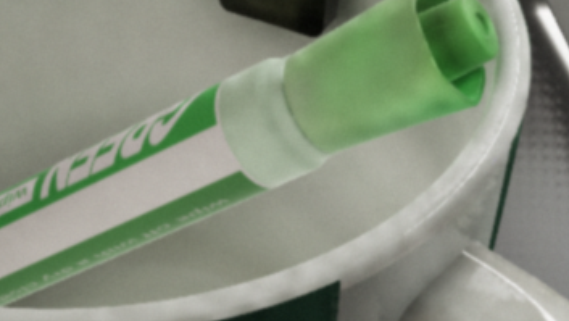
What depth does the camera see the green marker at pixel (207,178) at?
175 mm.

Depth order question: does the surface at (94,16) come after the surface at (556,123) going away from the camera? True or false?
False.

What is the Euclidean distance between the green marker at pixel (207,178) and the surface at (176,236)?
74 mm.

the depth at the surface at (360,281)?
134 mm.

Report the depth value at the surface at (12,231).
194 mm.

